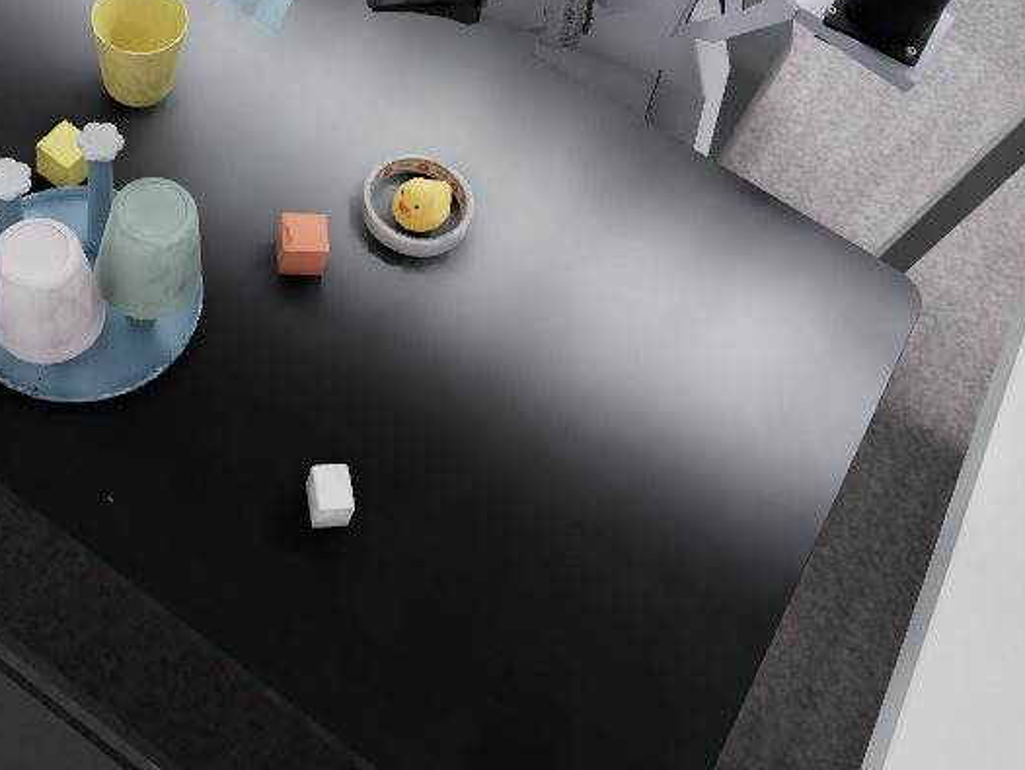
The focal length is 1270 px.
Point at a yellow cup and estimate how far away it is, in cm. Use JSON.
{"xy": [131, 43], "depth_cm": 106.8}
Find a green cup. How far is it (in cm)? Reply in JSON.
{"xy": [137, 283], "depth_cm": 85.5}
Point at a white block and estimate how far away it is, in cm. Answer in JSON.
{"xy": [334, 484], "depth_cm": 86.4}
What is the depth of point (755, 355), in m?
1.007
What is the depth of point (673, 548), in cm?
90.7
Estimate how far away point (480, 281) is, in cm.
101.0
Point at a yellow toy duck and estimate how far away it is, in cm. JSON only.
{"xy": [429, 199], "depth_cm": 99.9}
